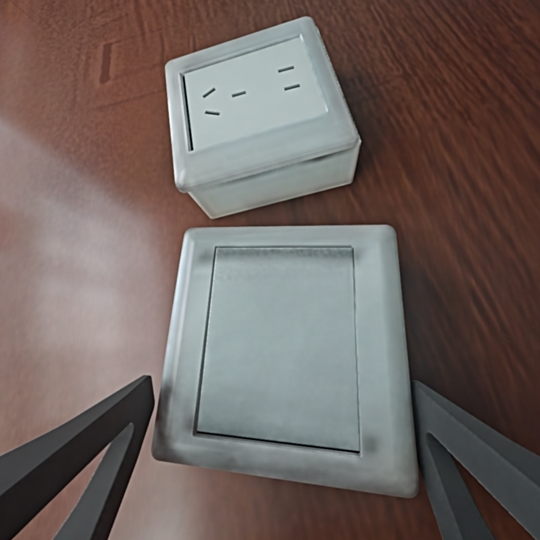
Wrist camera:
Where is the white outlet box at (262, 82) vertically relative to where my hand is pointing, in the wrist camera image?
up by 11.3 centimeters
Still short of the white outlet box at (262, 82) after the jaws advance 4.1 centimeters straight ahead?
yes
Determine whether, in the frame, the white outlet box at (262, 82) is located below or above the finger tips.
above
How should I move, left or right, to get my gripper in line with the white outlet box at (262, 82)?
left
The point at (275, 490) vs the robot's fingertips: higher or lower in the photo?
lower
